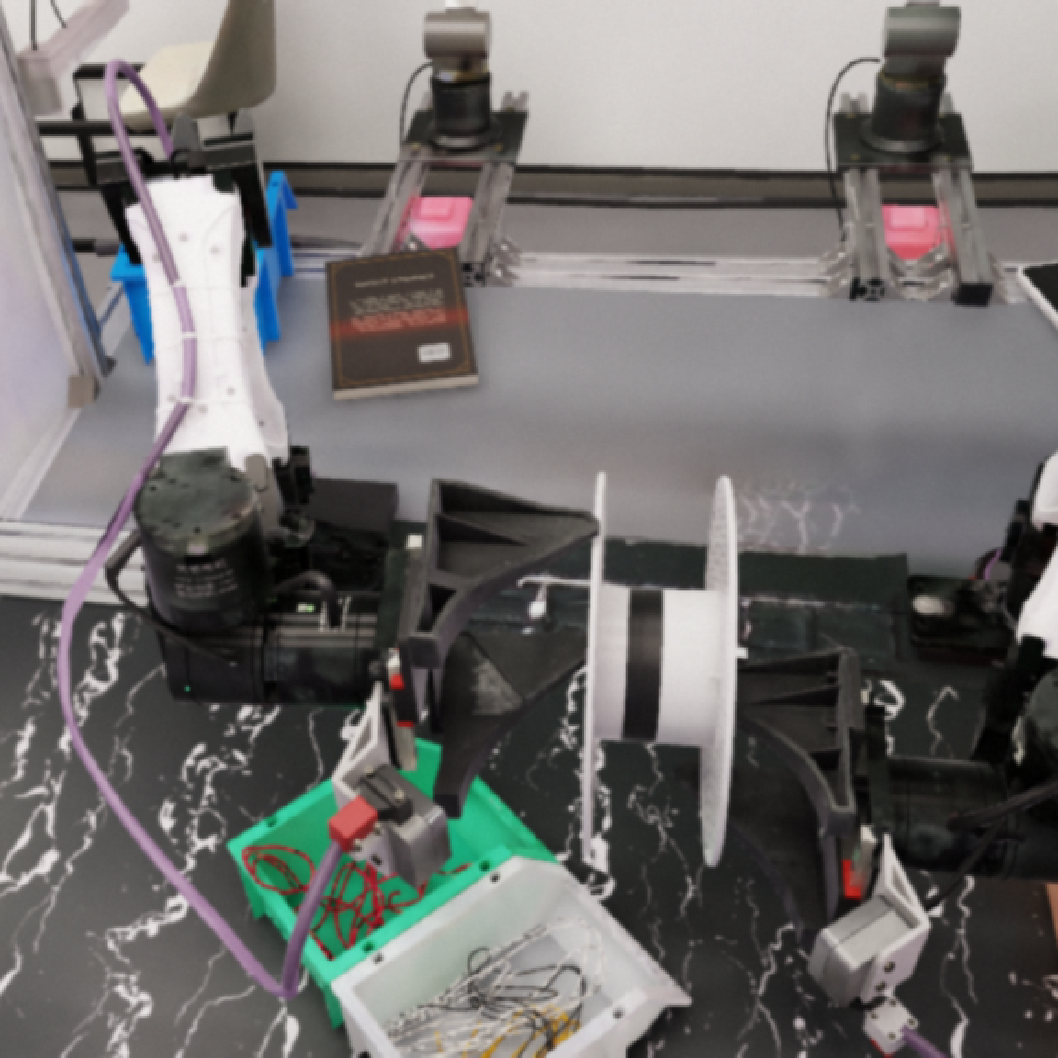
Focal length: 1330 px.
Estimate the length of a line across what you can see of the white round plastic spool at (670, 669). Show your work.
Physical size ≈ 6.6 cm
Endpoints: (586, 666), (736, 672)
Size in pixels = √((736 - 586)² + (672 - 666)²) = 150 px
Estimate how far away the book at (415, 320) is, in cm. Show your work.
Physical size ≈ 14.3 cm
Endpoints: (329, 331), (468, 314)
Size in pixels = √((468 - 329)² + (331 - 314)²) = 140 px
Depth = focal length · physical size / size in pixels = 1330 · 14.3 / 140 = 135.8 cm
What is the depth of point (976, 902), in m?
0.869
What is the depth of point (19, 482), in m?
1.275
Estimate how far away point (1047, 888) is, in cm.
86.9
